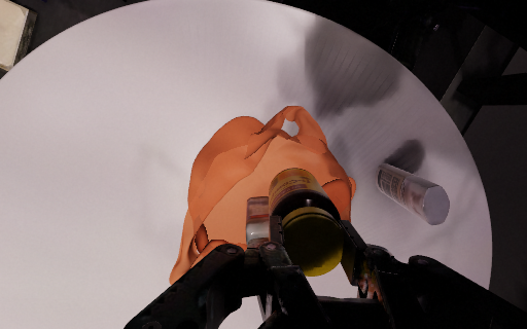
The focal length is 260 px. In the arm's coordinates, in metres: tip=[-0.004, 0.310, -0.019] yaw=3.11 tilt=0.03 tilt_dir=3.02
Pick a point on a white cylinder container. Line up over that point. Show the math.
White cylinder container: pixel (385, 184)
Going straight down, the gripper lands at: (298, 209)
Offset right in the image ≈ 0.147 m
Offset up in the image ≈ -0.016 m, after correcting for the viewing angle (in raw pixels, the point is above the landing spot)
Image right, in the arm's axes = (cos(yaw), sin(yaw)) = (cos(3.11), sin(3.11)) = (-1.000, 0.032)
Image up, in the arm's axes = (-sin(yaw), cos(yaw)) = (-0.032, -1.000)
Move = offset right × image right + offset up × image up = 0.147 × (-1.000, 0.032) + (-0.016) × (-0.032, -1.000) = (-0.146, 0.021) m
New position = tip + move = (-0.004, 0.310) + (-0.146, 0.021) = (-0.150, 0.331) m
Distance to move = √((-0.146)² + 0.021²) = 0.148 m
Lined up before the move (within 0.02 m)? 0.148 ≥ 0.02, so no
